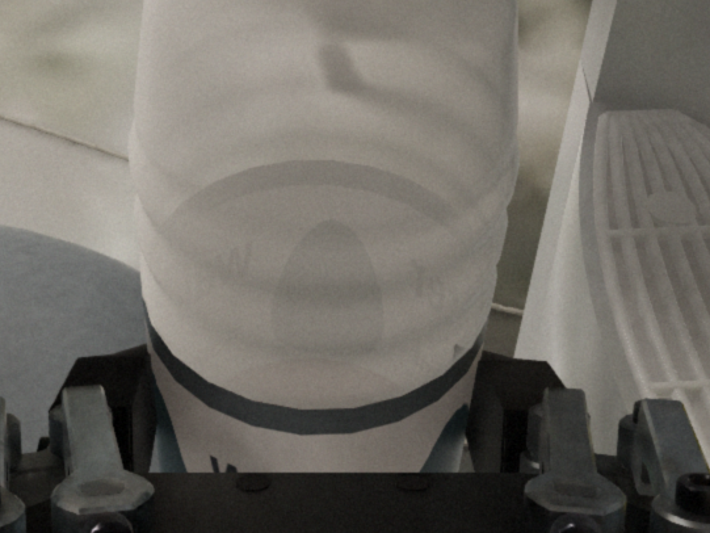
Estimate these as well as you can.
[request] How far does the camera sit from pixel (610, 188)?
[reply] About 323 mm.
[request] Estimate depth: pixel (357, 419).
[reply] About 179 mm.
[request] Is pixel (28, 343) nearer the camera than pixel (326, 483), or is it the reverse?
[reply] Pixel (326, 483).
